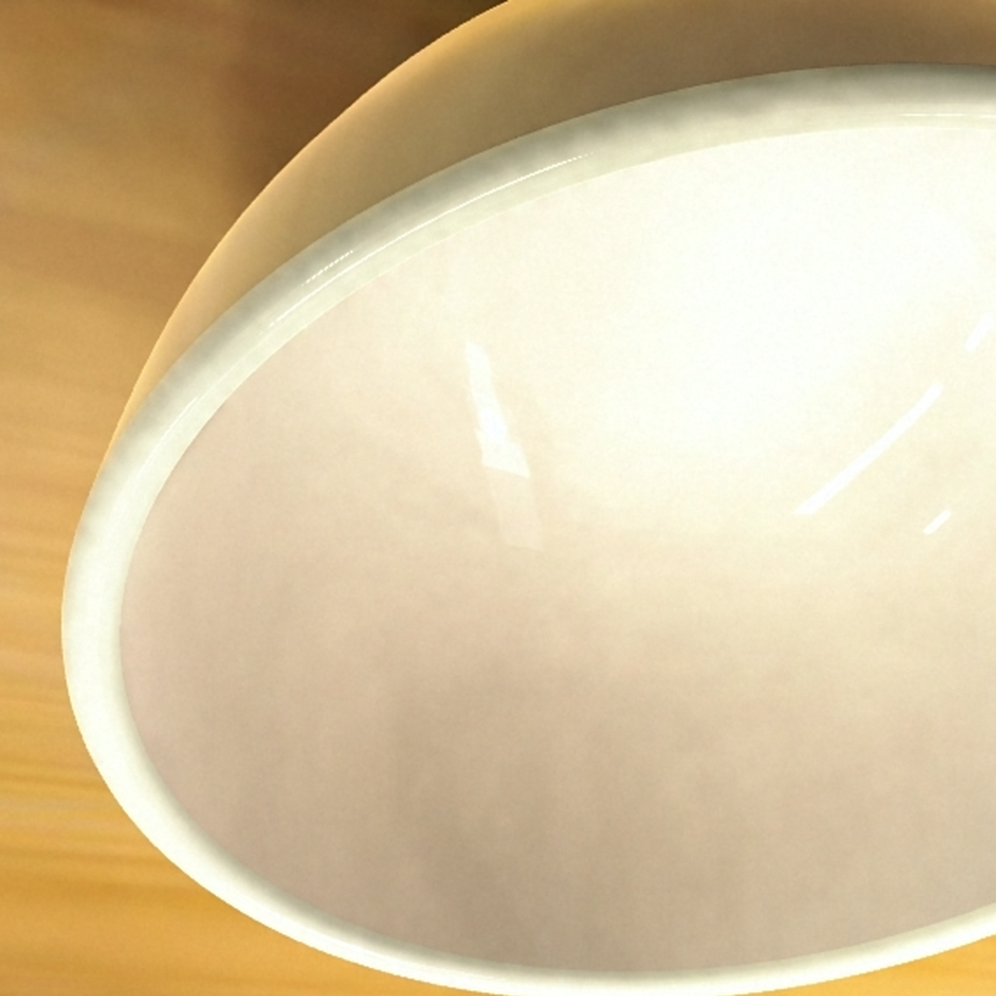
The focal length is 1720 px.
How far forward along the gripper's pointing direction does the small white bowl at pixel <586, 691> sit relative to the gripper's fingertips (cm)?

About 8.3 centimeters

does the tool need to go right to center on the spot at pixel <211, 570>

No

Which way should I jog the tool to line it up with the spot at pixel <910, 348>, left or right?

Right

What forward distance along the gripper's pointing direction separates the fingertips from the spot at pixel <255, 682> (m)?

About 0.056 meters

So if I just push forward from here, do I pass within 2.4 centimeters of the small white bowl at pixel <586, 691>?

No

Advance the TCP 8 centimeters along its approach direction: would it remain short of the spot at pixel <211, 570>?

No

